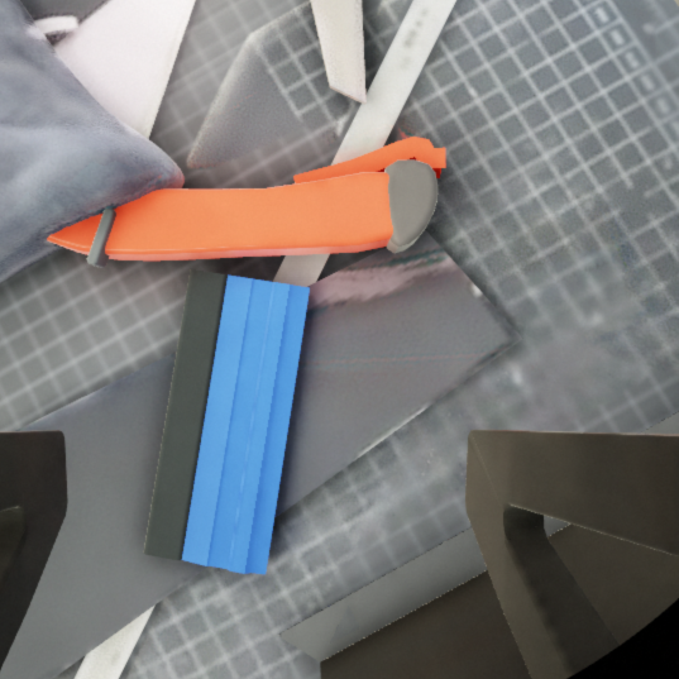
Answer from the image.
How would you describe where the orange utility knife is, relative to the fingers, on all three gripper axes? Give it in m. Format: JSON Use signs: + is left and up and forward.
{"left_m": -0.009, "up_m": 0.042, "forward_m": 0.091}
Please report the left/right offset of the blue black ridged block from the gripper. Give it in m. Format: JSON Count left as positive.
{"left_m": 0.008}
Would the blue black ridged block remain out ahead of the end effector after it moves 0.2 meters forward? Format: JSON
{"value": false}
Quick one: fingertip distance to the surface at (656, 587)? Give it in m. Format: JSON
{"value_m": 0.117}
